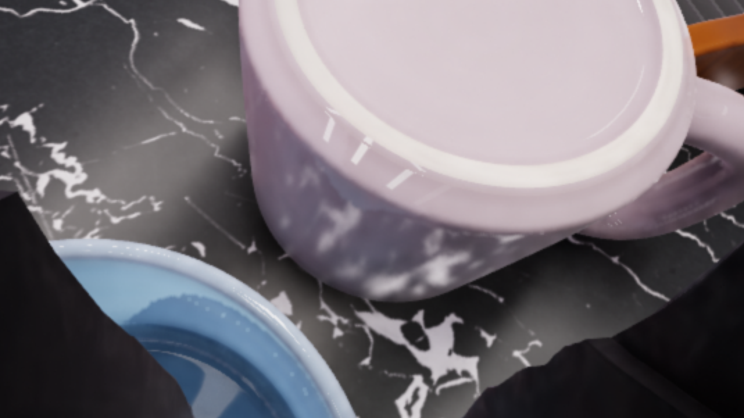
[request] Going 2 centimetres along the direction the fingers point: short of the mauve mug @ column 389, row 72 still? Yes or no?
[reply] Yes.
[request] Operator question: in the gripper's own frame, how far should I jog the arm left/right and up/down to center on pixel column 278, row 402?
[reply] Left 0.9 centimetres, then down 4.1 centimetres.
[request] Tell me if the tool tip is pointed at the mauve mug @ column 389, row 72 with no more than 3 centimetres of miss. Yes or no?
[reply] No.
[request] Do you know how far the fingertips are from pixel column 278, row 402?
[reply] Around 7.6 centimetres.
